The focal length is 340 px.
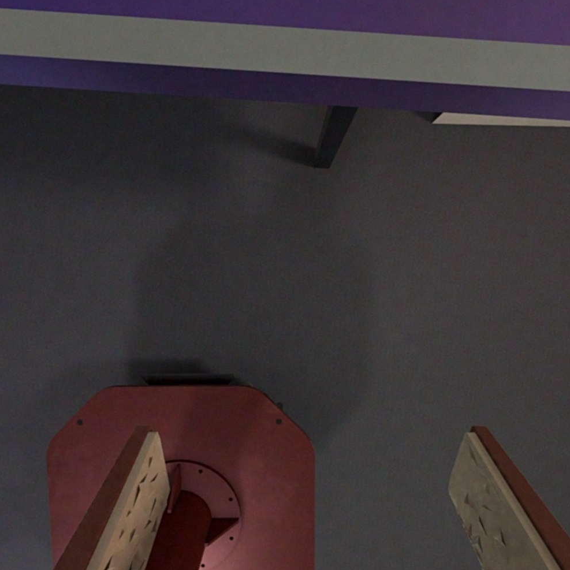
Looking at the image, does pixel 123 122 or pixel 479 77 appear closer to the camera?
pixel 479 77

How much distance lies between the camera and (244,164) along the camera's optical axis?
35.78 inches

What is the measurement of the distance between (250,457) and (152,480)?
2.325 feet

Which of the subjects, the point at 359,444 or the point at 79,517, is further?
the point at 359,444

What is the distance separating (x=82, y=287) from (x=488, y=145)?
1144 mm

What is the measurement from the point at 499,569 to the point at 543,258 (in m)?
1.08

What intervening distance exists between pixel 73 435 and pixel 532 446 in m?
1.17

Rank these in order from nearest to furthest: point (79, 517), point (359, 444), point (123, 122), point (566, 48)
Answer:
point (566, 48), point (79, 517), point (123, 122), point (359, 444)

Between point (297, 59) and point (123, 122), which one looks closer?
point (297, 59)

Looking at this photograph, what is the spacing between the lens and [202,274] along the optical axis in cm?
92.9

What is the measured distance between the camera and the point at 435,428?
959 millimetres

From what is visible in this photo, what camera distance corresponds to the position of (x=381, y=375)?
948 millimetres

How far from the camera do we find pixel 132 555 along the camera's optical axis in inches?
2.73

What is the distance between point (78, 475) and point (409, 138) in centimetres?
110.7

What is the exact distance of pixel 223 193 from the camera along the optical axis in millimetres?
914

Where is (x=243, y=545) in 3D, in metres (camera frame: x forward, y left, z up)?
(0.728, 0.087, -0.557)

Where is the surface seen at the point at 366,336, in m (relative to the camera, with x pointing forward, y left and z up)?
(0.941, -0.224, -0.143)

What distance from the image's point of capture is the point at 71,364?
94.7 centimetres

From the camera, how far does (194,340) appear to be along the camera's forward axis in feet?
3.09

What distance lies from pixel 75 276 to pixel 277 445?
692 millimetres

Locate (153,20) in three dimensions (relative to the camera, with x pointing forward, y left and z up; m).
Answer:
(0.160, 0.061, 0.122)

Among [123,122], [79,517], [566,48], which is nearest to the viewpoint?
[566,48]

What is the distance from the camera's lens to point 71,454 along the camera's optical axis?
71.4cm
